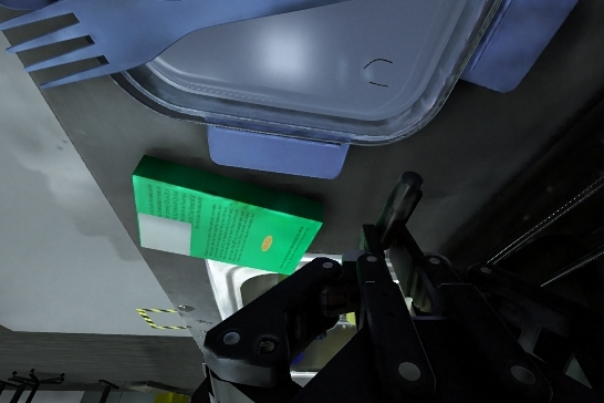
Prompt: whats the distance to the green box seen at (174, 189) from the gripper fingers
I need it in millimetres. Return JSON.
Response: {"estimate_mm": 135}

